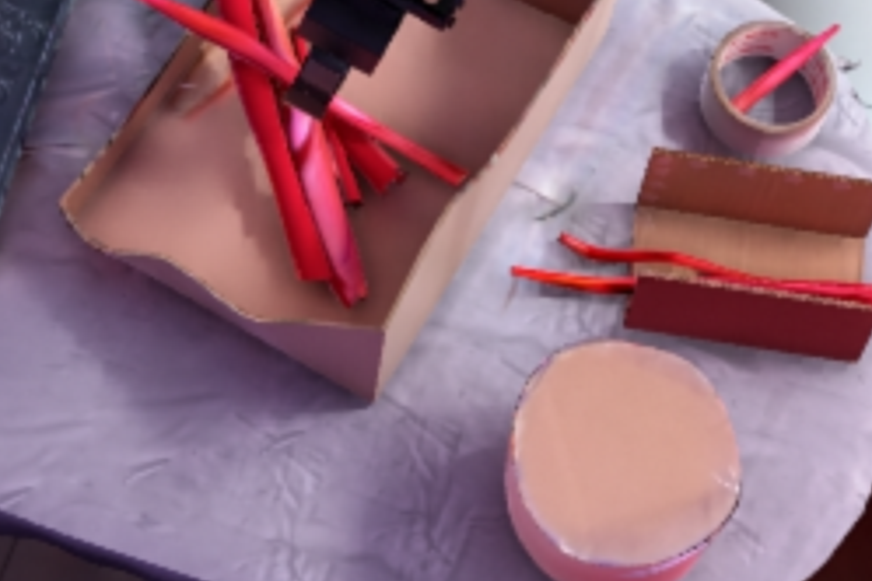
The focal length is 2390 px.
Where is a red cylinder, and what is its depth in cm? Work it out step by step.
Location: (611, 439)
Endpoints: (508, 449), (738, 495)
Apparent size = sqrt((738 - 508)^2 + (495 - 449)^2) = 235 px
Actual size ≈ 13.5 cm
Distance from the camera = focal length * actual size / apparent size = 2390 * 13.5 / 235 = 137.3 cm
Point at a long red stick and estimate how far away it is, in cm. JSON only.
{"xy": [232, 40], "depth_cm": 157.2}
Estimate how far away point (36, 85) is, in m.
1.601
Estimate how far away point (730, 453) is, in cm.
140.0
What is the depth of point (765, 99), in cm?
164.0
